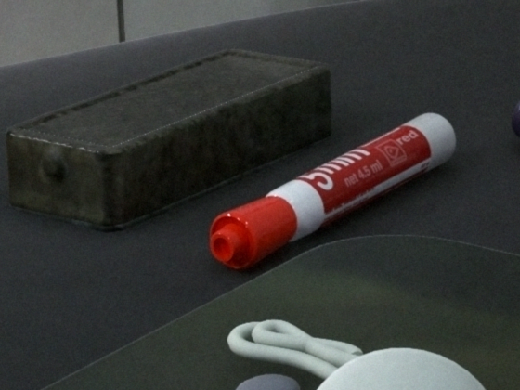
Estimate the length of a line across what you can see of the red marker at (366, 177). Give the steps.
Physical size ≈ 1.7 cm
Endpoints: (352, 149), (376, 197)
Size in the image = √((376 − 352)² + (197 − 149)²) = 54 px
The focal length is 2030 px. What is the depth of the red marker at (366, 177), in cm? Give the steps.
Depth = focal length × physical size / size in the image = 2030 × 1.7 / 54 = 63.9 cm
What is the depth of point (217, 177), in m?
0.688
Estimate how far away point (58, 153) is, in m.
0.656
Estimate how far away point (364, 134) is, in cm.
73.8
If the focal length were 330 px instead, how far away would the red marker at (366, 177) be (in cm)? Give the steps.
Depth = focal length × physical size / size in the image = 330 × 1.7 / 54 = 10.4 cm
